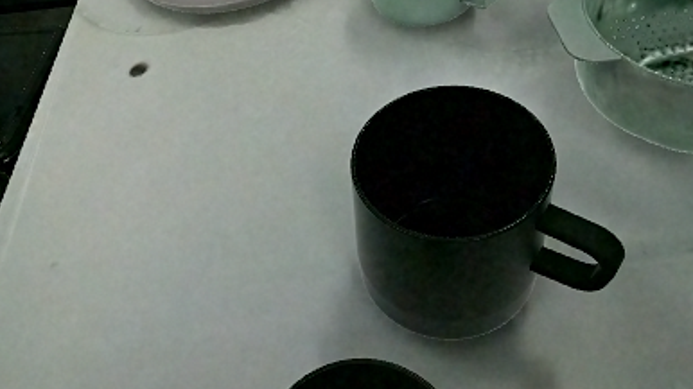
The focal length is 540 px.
### How far is the spot at (x=482, y=259) from me, looking through this camera? Roughly is fine. Don't use digits.
twenty-eight centimetres

### How far is the spot at (x=627, y=15) from me, looking through this camera? Roughly is fine. Don't use digits.
forty-eight centimetres

### How far is the spot at (x=372, y=138) from me, looking through this camera? Roughly is fine. Don't use digits.
thirty-three centimetres

### How far is the spot at (x=613, y=54) from me, looking through this camera? Roughly is fine. Don't use digits.
thirty-seven centimetres

